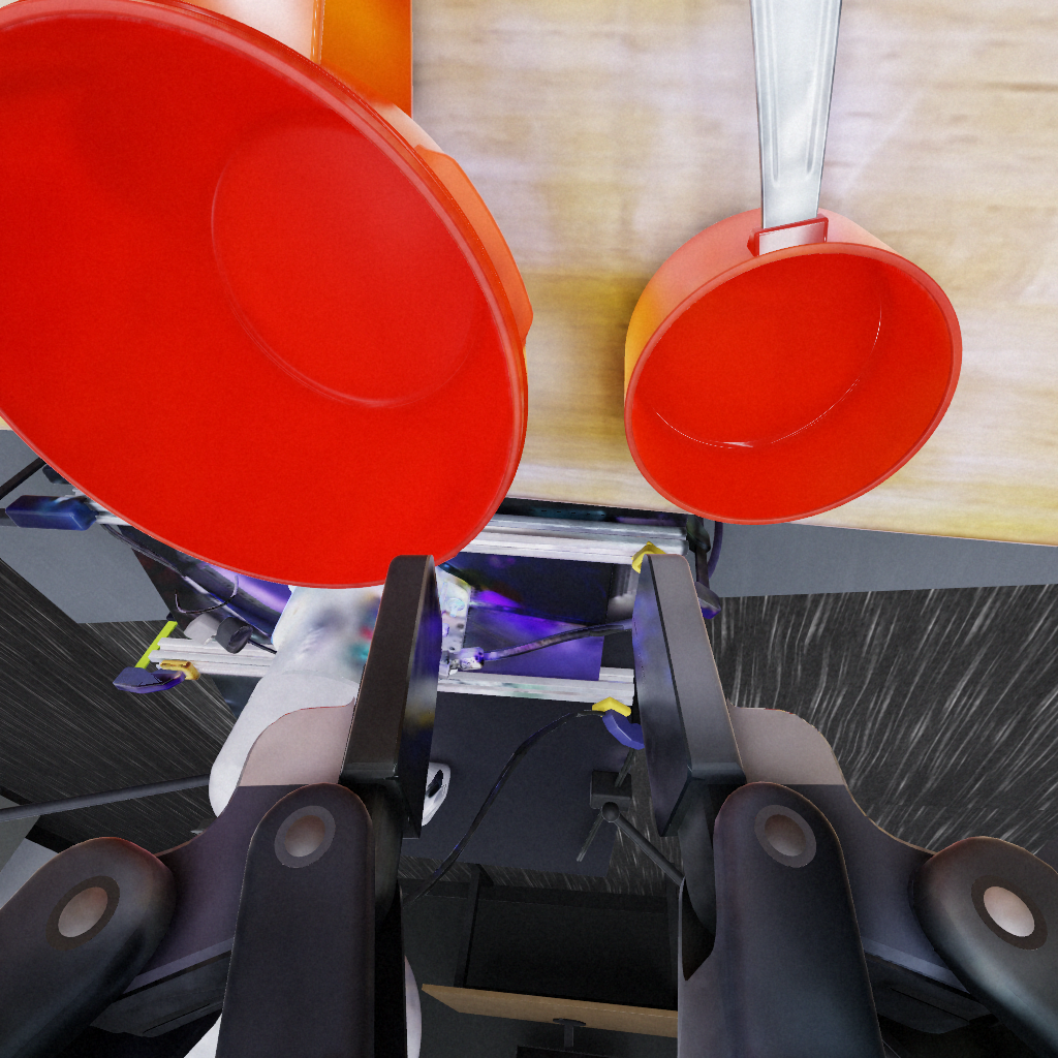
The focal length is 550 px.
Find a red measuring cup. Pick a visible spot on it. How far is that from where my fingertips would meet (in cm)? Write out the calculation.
Where the fingertips would meet: at (537, 592), depth ≈ 9.8 cm
Red measuring cup: at (773, 324), depth ≈ 18.2 cm
Ahead = object depth − fingertip depth = 18.2 − 9.8 = 8.4 cm
Right of the fingertips ≈ 8.0 cm
Down from the fingertips ≈ -7.9 cm
Straight-line distance = √(ahead² + right² + down²) = √(8.4² + 8.0² + (-7.9)²) = 14.0 cm
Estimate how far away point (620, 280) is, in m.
0.181
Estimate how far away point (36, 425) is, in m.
0.149
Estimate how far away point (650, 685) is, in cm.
8.4
